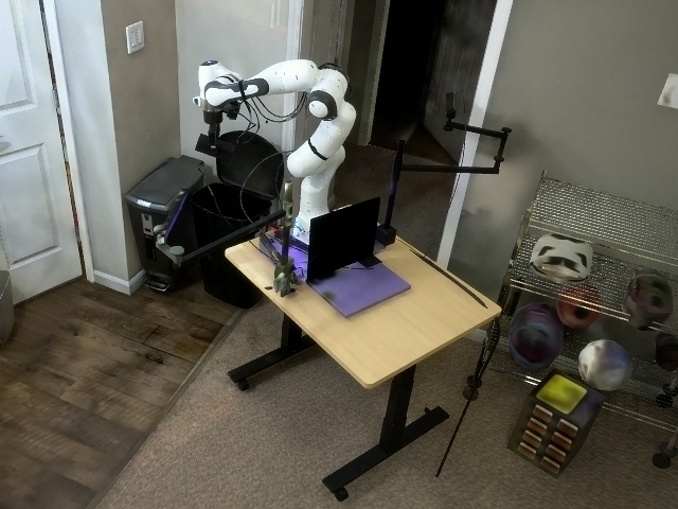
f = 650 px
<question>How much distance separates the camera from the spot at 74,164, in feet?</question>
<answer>10.2 ft.</answer>
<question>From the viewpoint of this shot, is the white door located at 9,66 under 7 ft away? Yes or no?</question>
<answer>No.</answer>
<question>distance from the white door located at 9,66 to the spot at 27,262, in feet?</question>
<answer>3.3 ft.</answer>
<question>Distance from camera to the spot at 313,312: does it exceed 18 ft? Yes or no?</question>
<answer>No.</answer>
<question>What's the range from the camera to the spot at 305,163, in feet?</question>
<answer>8.0 ft.</answer>
